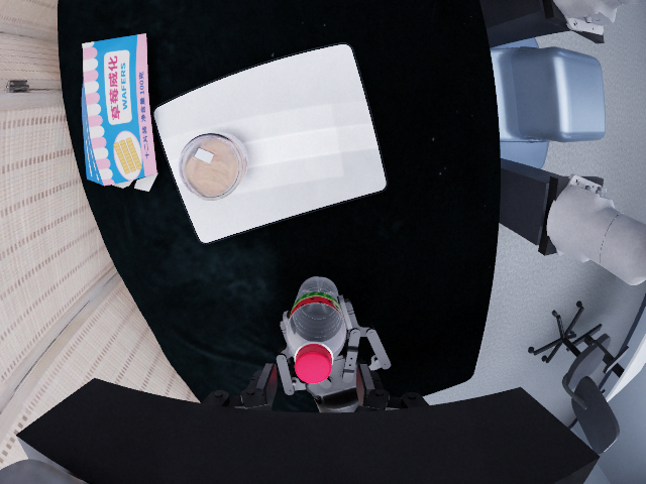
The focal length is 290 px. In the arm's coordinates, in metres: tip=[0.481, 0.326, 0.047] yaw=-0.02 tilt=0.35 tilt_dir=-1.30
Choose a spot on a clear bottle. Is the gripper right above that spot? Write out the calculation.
Clear bottle: pixel (312, 311)
Where the gripper would land: (314, 361)
Gap right in the image ≈ 0.004 m
Gap up in the image ≈ 0.000 m
Image right, in the arm's axes = (cos(yaw), sin(yaw)) = (cos(-0.02), sin(-0.02)) = (1.000, -0.020)
Image up, in the arm's axes = (-sin(yaw), cos(yaw)) = (0.020, 1.000)
Move = gap right * image right + gap up * image up = 0.004 * (1.000, -0.020) + 0.000 * (0.020, 1.000) = (0.004, 0.000) m
Goal = tip + move = (0.481, 0.326) + (0.004, 0.000) = (0.485, 0.326) m
Distance to move = sqrt(0.004^2 + 0.000^2) = 0.004 m
Lined up (within 0.02 m)? 0.004 < 0.02, so yes
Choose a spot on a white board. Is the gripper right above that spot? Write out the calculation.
White board: pixel (295, 174)
Where the gripper would land: (314, 361)
Gap right in the image ≈ -0.006 m
Gap up in the image ≈ 0.095 m
Image right, in the arm's axes = (cos(yaw), sin(yaw)) = (cos(-0.02), sin(-0.02)) = (1.000, -0.020)
Image up, in the arm's axes = (-sin(yaw), cos(yaw)) = (0.020, 1.000)
Move = gap right * image right + gap up * image up = -0.006 * (1.000, -0.020) + 0.095 * (0.020, 1.000) = (-0.004, 0.095) m
Goal = tip + move = (0.481, 0.326) + (-0.004, 0.095) = (0.477, 0.421) m
Distance to move = sqrt((-0.004)^2 + 0.095^2) = 0.095 m
Lined up (within 0.02 m)? 0.095 >= 0.02, so no
